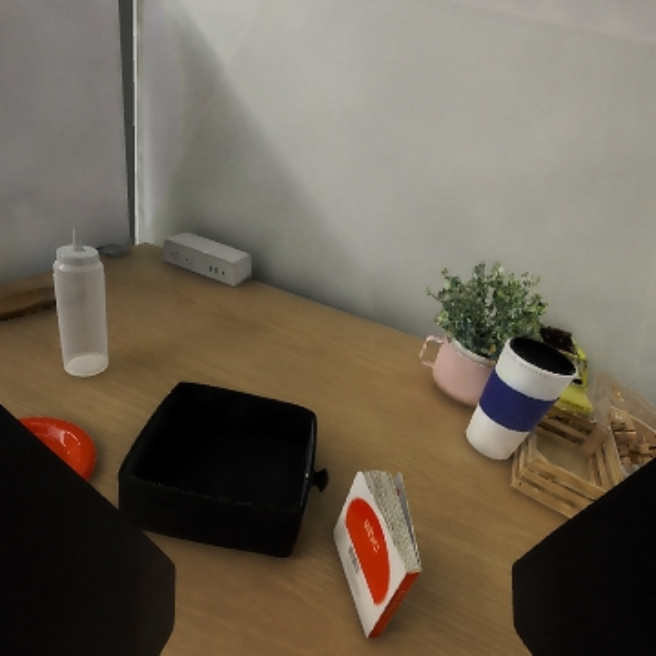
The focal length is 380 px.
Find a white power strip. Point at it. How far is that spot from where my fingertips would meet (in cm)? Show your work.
Where the fingertips would meet: at (344, 591), depth ~ 7.0 cm
White power strip: at (206, 252), depth ~ 80.8 cm
Ahead = object depth - fingertip depth = 80.8 - 7.0 = 73.8 cm
Right of the fingertips ~ -25.6 cm
Down from the fingertips ~ -21.1 cm
Total distance = sqrt(ahead**2 + right**2 + down**2) = sqrt(73.8**2 + (-25.6)**2 + (-21.1)**2) = 80.9 cm
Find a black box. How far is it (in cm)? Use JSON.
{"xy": [243, 447], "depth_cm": 43.7}
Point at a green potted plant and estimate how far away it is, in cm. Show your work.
Location: (485, 341)
Edge pixels: (443, 327), (537, 293)
Apparent size = sqrt((537 - 443)**2 + (327 - 293)**2) = 100 px
Actual size ~ 16.3 cm
Depth = focal length * actual size / apparent size = 380 * 16.3 / 100 = 61.9 cm
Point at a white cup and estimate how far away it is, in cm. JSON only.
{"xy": [511, 387], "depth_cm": 48.4}
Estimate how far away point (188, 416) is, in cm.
45.3
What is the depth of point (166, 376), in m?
0.53
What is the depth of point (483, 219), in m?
0.72
